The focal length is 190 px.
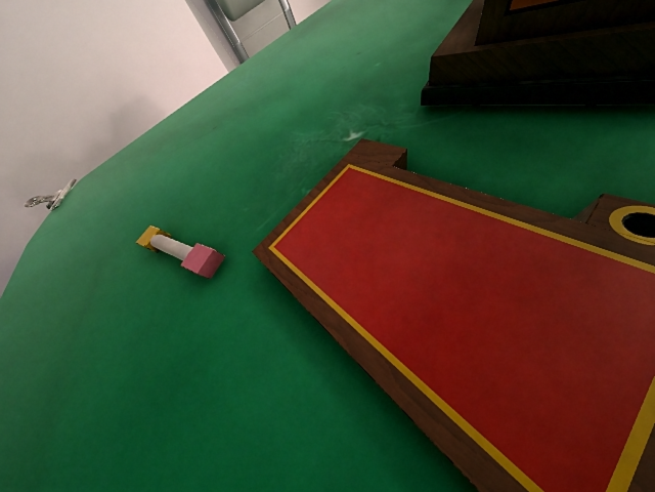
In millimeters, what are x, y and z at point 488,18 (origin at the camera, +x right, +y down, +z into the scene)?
(74, -104, 89)

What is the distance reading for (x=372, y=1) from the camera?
0.925ft

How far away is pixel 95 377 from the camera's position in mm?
108

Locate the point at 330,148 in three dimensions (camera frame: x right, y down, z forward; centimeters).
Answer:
(0.2, -7.1, 14.1)

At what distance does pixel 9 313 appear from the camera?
0.585 feet

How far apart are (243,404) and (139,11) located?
2053 mm

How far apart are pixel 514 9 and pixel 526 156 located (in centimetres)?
6.2

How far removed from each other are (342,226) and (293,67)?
28.6 centimetres

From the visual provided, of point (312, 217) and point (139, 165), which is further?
point (139, 165)

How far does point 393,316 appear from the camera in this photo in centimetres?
6.2

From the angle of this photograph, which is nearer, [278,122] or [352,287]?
[352,287]

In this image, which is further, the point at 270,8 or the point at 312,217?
the point at 270,8

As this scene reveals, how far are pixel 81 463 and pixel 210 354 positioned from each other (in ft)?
0.234

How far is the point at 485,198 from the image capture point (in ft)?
0.232

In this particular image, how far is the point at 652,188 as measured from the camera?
0.068 metres

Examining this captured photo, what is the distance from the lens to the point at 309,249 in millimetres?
85

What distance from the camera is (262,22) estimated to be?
560 mm
